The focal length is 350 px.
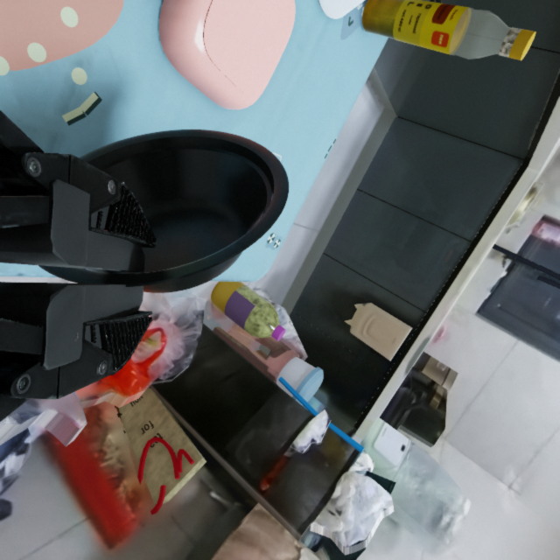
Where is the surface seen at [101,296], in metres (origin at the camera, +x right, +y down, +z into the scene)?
(-0.072, 0.007, 0.143)

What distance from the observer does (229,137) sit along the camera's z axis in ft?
0.859

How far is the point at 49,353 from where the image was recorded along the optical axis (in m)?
0.110

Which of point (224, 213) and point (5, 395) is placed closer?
point (5, 395)

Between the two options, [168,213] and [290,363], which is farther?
[290,363]

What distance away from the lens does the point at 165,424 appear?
1.060 m

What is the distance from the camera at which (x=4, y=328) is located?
95 millimetres

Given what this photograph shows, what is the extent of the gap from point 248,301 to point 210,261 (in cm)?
112.8

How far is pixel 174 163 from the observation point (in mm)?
275

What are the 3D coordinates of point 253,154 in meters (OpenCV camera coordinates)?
(-0.019, -0.089, 0.250)

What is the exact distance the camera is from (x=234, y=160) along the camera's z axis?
0.860 feet

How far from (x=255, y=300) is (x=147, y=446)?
0.575 meters

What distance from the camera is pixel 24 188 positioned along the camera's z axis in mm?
110

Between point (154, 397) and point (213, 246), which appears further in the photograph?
point (154, 397)

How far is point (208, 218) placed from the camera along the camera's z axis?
26.8cm

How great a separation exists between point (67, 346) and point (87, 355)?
13mm

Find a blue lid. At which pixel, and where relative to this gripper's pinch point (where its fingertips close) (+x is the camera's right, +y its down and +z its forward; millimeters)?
[311,382], offset (197, 391, 1145)

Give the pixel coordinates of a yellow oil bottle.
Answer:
(430, 32)

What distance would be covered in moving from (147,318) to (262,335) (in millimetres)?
1127
